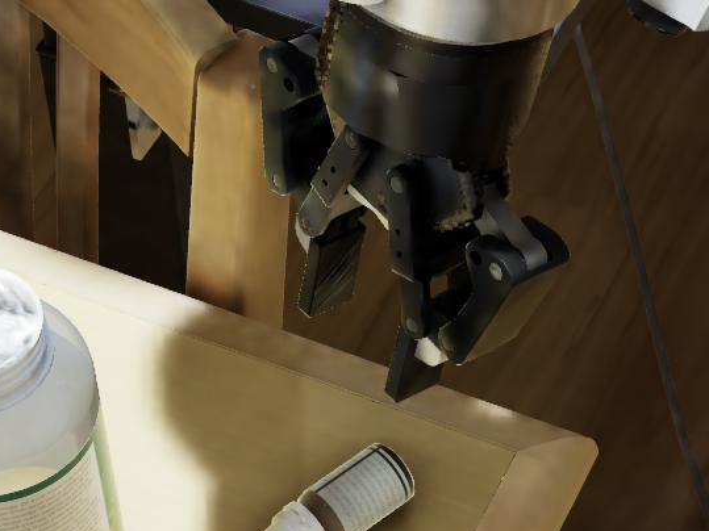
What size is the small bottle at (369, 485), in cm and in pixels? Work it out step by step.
Real size ≈ 4.1 cm
Opposite edges: (319, 521), (403, 462)
Apparent size = √((403 − 319)² + (521 − 462)²) = 103 px
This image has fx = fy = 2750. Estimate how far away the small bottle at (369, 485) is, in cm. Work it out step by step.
Distance = focal length × real size ÷ apparent size = 2750 × 4.1 ÷ 103 = 109.5 cm
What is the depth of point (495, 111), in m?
0.895
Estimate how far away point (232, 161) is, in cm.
111.5
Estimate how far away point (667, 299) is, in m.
2.127
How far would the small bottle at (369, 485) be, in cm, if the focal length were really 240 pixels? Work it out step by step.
Distance = focal length × real size ÷ apparent size = 240 × 4.1 ÷ 103 = 9.6 cm
